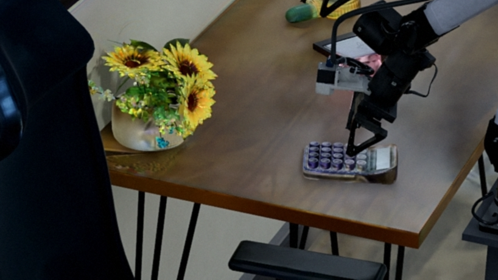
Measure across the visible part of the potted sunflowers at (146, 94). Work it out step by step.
True span ≈ 19.4 cm
Edges: (99, 95), (214, 94)
Span in pixels = √((214 - 99)² + (95 - 94)²) = 115 px
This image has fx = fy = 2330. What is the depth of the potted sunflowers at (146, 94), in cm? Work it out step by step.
Depth = focal length × true span / span in pixels = 2330 × 19.4 / 115 = 393.1 cm
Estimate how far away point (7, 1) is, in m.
3.379
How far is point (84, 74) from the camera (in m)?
3.661
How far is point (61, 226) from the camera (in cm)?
360.1
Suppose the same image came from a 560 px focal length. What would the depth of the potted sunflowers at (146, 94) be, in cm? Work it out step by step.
Depth = focal length × true span / span in pixels = 560 × 19.4 / 115 = 94.5 cm
